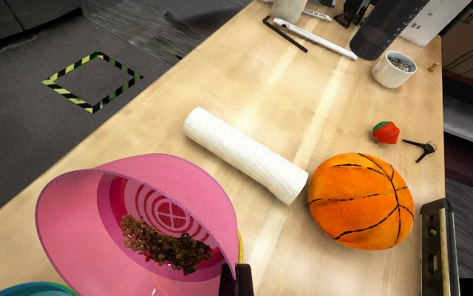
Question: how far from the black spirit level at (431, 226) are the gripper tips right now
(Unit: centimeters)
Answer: 40.1

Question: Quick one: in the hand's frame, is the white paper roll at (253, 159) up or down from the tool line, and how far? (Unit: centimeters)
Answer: up by 2.3

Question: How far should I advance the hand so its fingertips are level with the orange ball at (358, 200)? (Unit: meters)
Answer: 0.153

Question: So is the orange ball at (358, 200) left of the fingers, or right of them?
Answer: right

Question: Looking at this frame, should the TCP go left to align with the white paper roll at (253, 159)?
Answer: No

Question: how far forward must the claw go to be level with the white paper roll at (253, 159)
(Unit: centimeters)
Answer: 21.6

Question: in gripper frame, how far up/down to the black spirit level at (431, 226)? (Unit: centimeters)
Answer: down by 8.9

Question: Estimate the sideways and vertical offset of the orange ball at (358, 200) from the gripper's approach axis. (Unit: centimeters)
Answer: right by 14.8; down by 1.5

